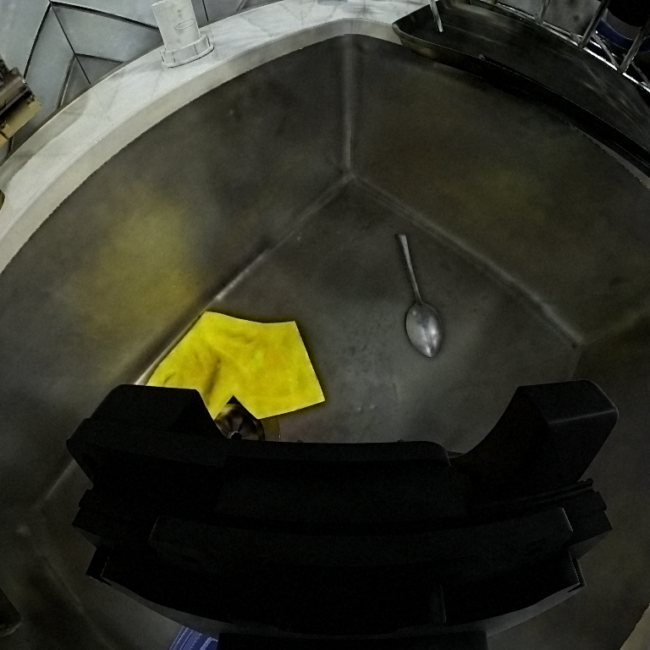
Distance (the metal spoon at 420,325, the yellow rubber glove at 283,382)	0.155 meters
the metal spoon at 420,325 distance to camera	0.328 meters
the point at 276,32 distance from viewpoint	0.190 meters
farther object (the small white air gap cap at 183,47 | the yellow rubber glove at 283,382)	The yellow rubber glove
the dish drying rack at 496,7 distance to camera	0.116 meters
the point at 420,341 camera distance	0.325 meters
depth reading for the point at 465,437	0.291 meters
